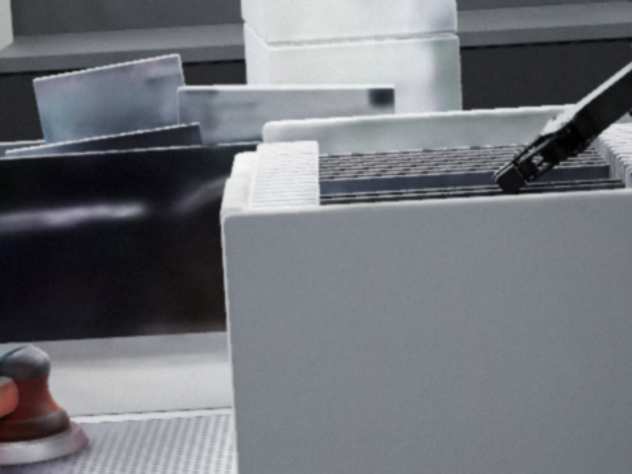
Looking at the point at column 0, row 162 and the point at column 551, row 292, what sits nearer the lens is the point at column 551, row 292.
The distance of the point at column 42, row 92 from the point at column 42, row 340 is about 26 cm.
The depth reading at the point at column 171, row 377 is 229 cm.
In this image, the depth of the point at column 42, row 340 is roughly 249 cm.
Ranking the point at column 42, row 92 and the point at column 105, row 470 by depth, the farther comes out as the point at column 42, row 92.
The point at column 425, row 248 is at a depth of 159 cm.
